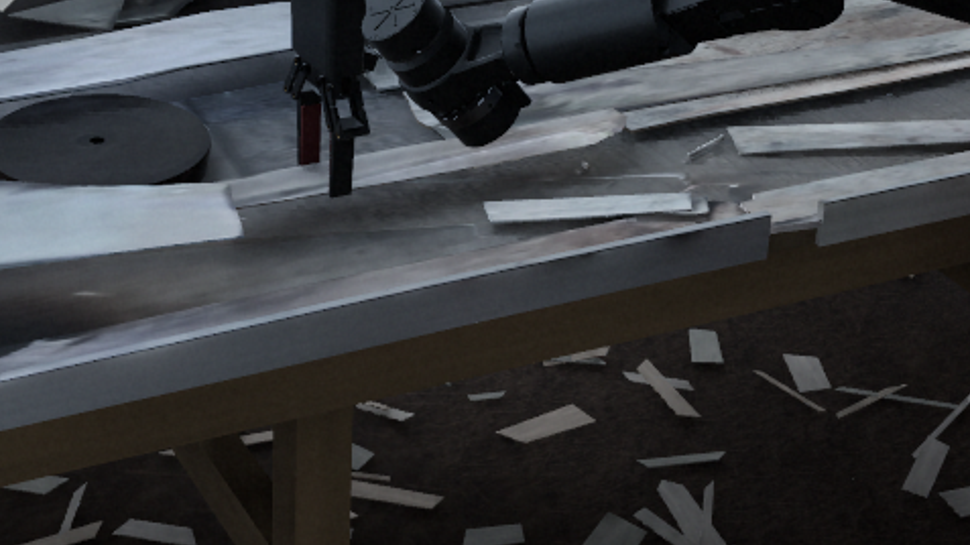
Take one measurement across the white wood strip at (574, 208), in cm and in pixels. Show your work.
Actual span ≈ 21.1 cm
Edges: (486, 212), (691, 203)
Span in the image = sqrt((691 - 486)^2 + (212 - 203)^2) = 205 px
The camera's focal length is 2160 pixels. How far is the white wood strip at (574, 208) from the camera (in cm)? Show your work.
Depth = focal length * actual span / span in the image = 2160 * 21.1 / 205 = 222.3 cm
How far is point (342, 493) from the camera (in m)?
2.166
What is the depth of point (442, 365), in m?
2.091
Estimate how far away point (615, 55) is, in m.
1.703
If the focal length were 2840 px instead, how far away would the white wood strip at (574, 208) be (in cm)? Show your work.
Depth = focal length * actual span / span in the image = 2840 * 21.1 / 205 = 292.3 cm
